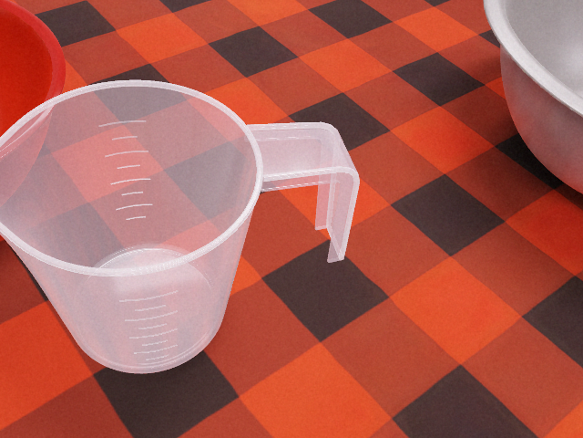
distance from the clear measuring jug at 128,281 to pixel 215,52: 0.237 m
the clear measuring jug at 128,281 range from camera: 0.167 m
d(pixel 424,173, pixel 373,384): 0.126 m
